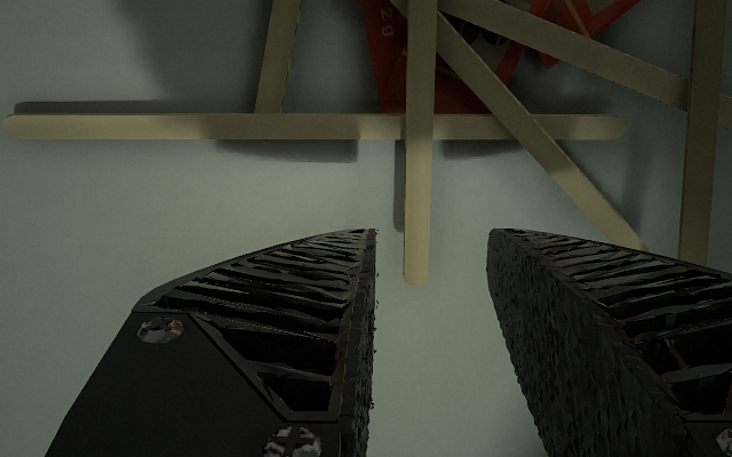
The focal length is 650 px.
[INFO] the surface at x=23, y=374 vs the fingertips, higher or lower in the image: lower
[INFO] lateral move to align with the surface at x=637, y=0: 2 in right
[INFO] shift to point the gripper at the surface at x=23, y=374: 4 in left, 2 in down
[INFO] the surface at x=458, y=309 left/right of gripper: right
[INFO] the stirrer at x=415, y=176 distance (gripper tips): 1 in
